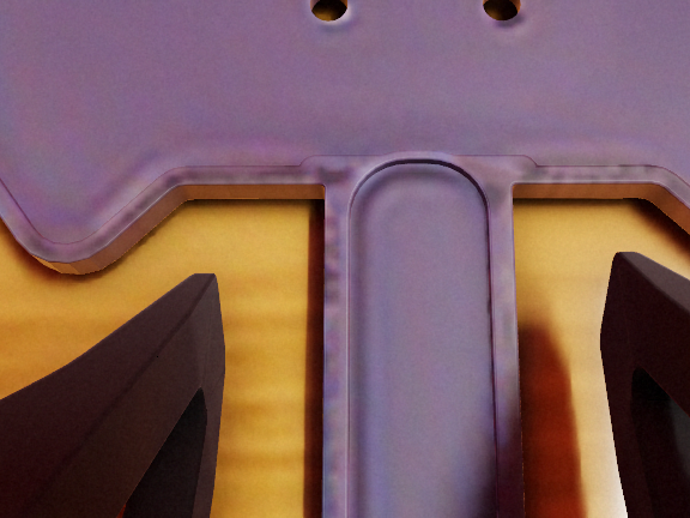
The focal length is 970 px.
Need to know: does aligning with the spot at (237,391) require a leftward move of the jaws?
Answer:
Yep
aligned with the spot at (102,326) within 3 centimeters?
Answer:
Nope
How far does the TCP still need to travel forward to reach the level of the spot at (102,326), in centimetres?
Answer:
About 1.3 centimeters along the axis.
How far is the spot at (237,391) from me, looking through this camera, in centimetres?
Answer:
It's about 13.6 centimeters away.
